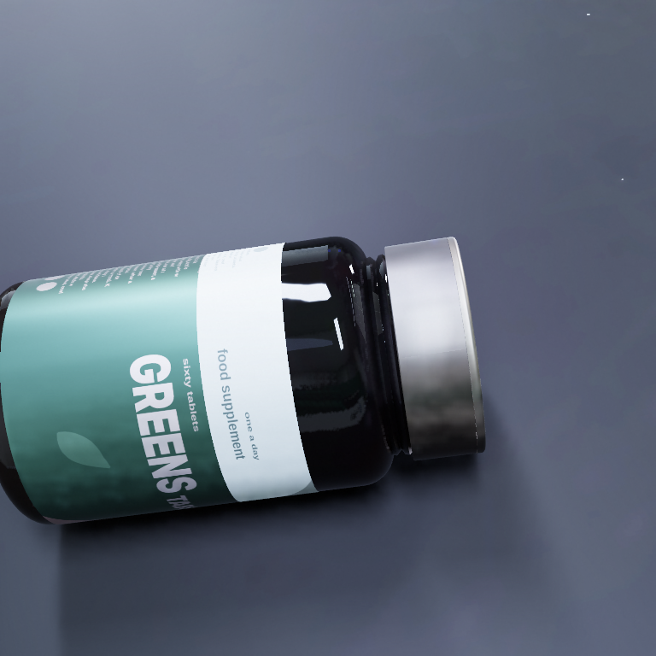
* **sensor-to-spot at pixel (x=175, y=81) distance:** 41.2 centimeters
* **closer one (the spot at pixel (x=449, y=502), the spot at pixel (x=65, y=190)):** the spot at pixel (x=449, y=502)
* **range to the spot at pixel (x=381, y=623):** 24.9 centimeters
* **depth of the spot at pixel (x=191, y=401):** 23.4 centimeters
